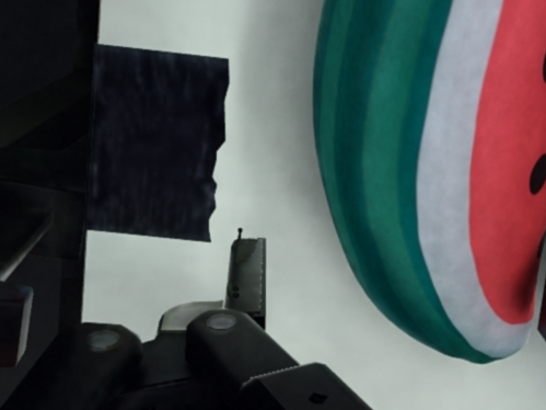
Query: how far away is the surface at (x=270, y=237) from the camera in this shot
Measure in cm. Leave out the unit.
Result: 20
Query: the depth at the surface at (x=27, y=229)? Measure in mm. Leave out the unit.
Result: 200
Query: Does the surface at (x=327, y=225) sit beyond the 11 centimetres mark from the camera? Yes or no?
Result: Yes.
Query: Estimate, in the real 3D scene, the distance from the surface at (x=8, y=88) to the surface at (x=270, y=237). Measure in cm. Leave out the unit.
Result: 85
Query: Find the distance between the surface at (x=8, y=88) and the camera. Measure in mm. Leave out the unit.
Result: 953
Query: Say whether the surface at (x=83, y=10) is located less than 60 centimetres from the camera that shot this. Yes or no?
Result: No.
